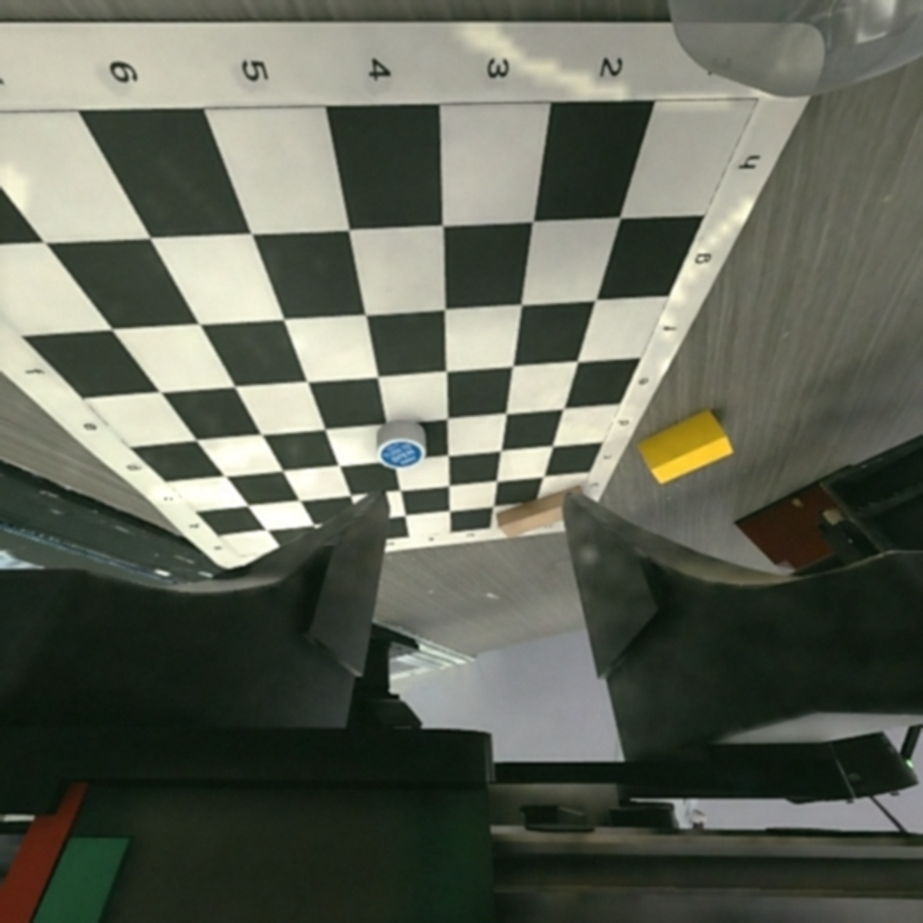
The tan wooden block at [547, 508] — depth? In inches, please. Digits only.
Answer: 12.9
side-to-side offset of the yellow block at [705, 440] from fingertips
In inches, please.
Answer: right 6.2
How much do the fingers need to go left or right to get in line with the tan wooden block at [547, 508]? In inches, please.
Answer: right 2.6
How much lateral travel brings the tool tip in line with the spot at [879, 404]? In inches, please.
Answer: right 11.8
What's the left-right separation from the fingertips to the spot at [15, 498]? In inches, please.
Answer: left 11.4
